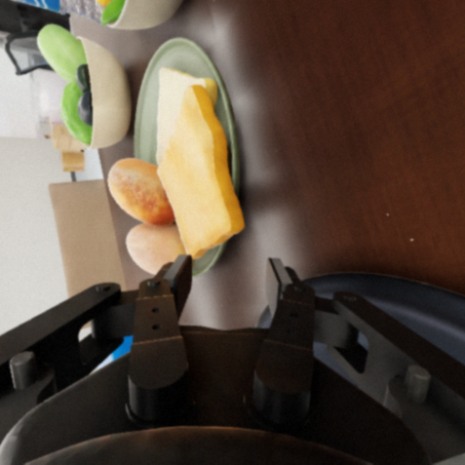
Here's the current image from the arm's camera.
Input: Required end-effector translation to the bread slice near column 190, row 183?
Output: 1.5 inches left, 1.7 inches up, 4.3 inches forward
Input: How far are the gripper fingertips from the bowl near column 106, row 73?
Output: roughly 15.8 inches
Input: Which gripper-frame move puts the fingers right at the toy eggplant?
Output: 8.4 inches left, 5.7 inches up, 11.0 inches forward
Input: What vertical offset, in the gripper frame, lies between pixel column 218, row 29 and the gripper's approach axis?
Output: 7.0 inches up
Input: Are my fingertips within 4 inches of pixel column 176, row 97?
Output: no
